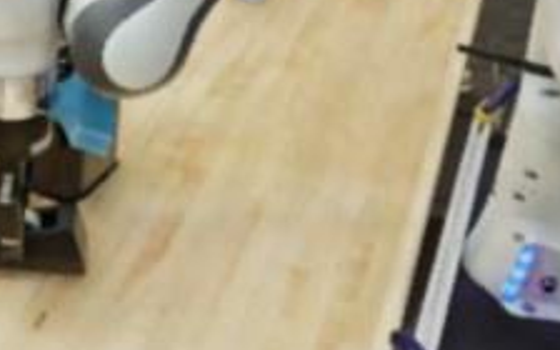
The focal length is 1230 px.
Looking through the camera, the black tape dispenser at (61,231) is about 1.23 m away.
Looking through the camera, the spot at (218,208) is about 1.41 m away.
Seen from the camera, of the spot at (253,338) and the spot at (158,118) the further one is the spot at (158,118).
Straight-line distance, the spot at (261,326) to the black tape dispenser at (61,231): 0.23 m.
